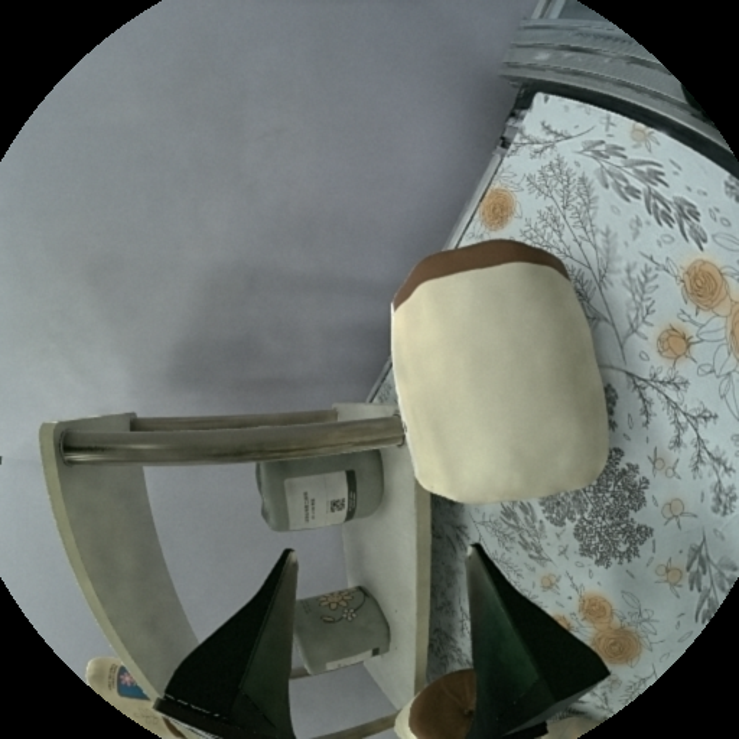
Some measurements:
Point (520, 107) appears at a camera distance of 165 mm.
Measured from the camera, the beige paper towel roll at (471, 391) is 108 mm away.
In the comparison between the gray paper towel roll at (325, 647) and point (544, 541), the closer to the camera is point (544, 541).
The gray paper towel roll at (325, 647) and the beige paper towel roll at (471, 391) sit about 333 mm from each other.
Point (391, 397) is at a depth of 382 mm.
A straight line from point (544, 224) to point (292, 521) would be 316 mm long.
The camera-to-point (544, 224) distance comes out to 169 mm.
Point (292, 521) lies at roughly 228 mm from the camera.
